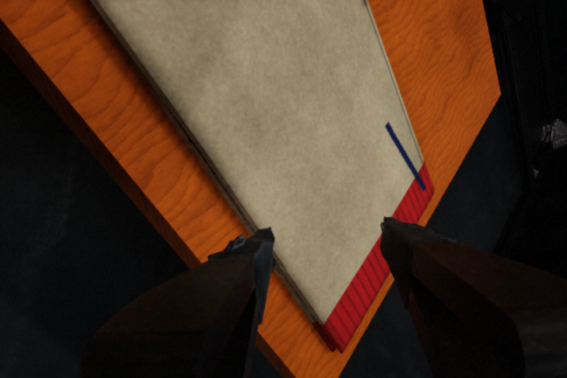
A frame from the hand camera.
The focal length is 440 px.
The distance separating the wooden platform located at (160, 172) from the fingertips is 0.08 meters.
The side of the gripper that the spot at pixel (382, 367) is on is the right.
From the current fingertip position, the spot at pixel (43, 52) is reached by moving 0.09 meters left, 0.05 meters up and 0.03 meters forward.
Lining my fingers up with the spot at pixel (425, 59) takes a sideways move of 0.09 meters right.
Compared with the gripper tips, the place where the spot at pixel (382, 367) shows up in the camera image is lower.
